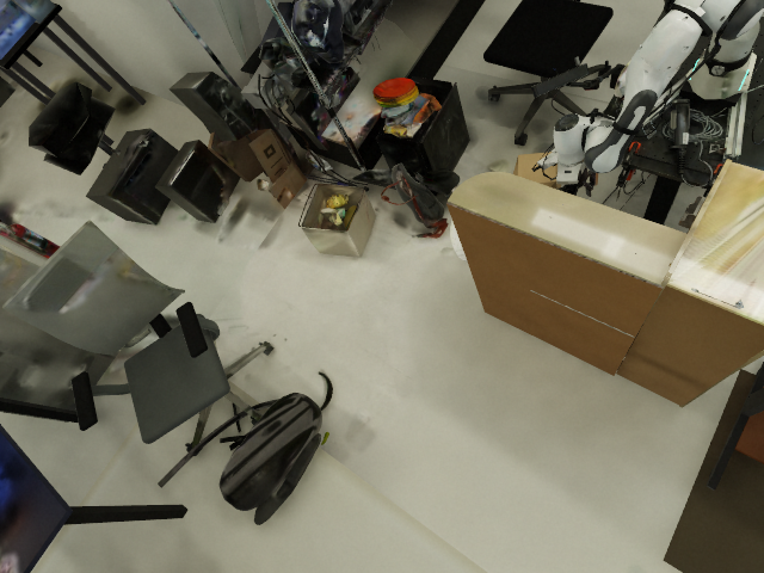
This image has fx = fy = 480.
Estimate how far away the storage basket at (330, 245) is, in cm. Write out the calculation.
Physical size ≈ 39.8 cm
Edge pixels: (333, 255), (340, 185)
Apparent size = √((340 - 333)² + (255 - 185)²) = 70 px
Depth = focal length · physical size / apparent size = 480 · 39.8 / 70 = 272.9 cm
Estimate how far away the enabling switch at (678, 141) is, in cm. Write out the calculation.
Physical size ≈ 25.3 cm
Edge pixels: (677, 174), (680, 99)
Apparent size = √((680 - 677)² + (174 - 99)²) = 75 px
Depth = focal length · physical size / apparent size = 480 · 25.3 / 75 = 161.9 cm
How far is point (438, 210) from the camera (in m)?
2.492
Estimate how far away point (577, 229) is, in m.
1.315
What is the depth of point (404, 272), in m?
2.552
